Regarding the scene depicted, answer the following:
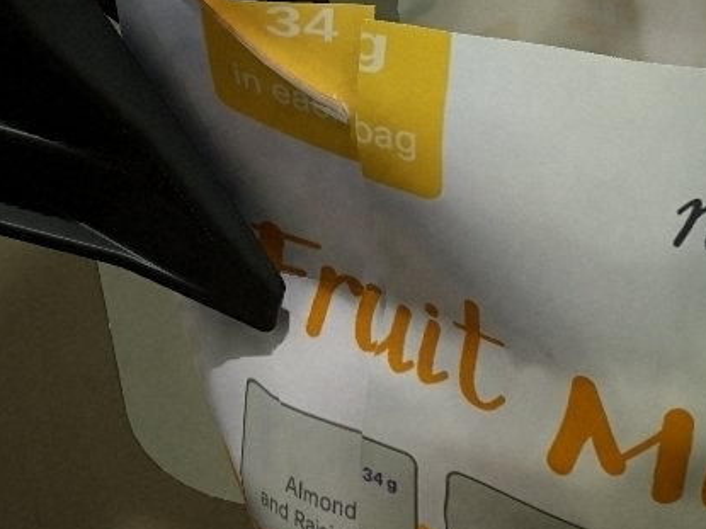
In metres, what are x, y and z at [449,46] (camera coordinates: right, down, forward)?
(0.015, -0.035, 0.807)

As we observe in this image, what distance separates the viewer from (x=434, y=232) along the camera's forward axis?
82.8 cm

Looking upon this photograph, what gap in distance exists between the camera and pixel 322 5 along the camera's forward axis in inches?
32.03

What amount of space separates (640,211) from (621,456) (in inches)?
1.92

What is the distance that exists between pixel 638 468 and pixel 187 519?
0.255 metres

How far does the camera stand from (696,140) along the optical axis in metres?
0.799

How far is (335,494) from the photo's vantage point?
880mm

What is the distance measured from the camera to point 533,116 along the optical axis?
2.651ft

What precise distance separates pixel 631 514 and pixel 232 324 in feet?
0.272

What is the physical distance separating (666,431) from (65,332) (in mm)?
308

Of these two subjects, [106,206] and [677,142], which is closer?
[677,142]

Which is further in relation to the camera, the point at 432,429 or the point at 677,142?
the point at 432,429

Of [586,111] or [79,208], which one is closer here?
[586,111]

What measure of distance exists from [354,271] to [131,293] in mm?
576

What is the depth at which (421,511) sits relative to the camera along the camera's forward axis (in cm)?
87.3

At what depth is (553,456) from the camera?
84.5cm

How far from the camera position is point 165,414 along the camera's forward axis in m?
1.400

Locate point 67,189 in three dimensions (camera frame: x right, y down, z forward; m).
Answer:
(-0.049, -0.013, 0.871)

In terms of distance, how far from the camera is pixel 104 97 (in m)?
0.841

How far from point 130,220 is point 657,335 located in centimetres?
10.2

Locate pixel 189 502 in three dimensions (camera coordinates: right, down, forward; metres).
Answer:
(-0.035, 0.050, 1.079)
